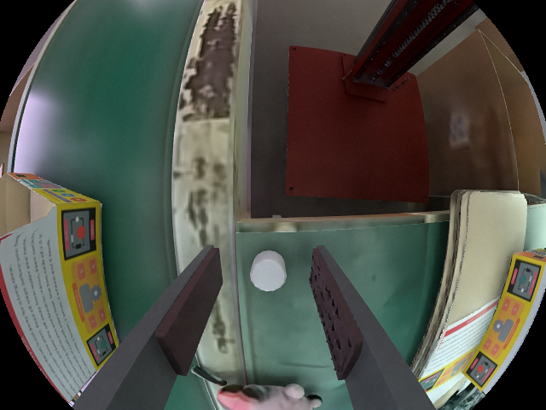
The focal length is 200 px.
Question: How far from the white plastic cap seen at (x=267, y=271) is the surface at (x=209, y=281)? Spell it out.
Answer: three centimetres

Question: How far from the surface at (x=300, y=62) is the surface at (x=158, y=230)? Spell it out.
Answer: seventy-one centimetres

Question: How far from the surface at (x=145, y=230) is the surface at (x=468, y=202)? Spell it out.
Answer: twenty-one centimetres

